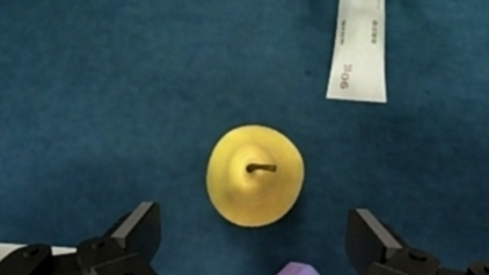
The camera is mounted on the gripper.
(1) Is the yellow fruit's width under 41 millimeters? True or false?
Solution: false
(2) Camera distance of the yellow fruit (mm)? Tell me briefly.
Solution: The scene depth at the yellow fruit is 192 millimeters.
